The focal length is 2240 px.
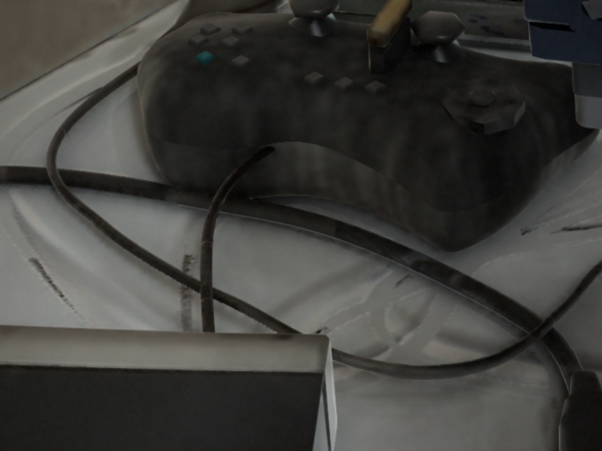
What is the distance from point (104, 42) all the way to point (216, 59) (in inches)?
4.78

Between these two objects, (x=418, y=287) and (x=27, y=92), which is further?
(x=27, y=92)

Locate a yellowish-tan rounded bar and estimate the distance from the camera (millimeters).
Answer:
(391, 13), 754 millimeters

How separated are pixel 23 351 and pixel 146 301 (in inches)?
4.12

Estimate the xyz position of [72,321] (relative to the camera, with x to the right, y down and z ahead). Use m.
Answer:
(-0.075, 0.031, 0.734)

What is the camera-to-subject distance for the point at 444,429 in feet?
2.243

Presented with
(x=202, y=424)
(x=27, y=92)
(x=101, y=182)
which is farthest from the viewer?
(x=27, y=92)

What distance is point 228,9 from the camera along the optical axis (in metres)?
0.862

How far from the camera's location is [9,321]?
0.736m

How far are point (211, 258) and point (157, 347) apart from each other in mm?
83

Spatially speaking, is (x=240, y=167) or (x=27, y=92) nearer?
(x=240, y=167)

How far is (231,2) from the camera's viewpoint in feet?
2.839

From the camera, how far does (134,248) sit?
739mm

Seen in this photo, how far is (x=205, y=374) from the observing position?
2.055 feet

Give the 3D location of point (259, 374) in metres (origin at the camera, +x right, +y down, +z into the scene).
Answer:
(-0.011, 0.042, 0.625)

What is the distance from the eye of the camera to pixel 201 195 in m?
0.778

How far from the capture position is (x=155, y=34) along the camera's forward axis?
88.0 cm

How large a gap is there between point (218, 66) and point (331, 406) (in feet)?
0.541
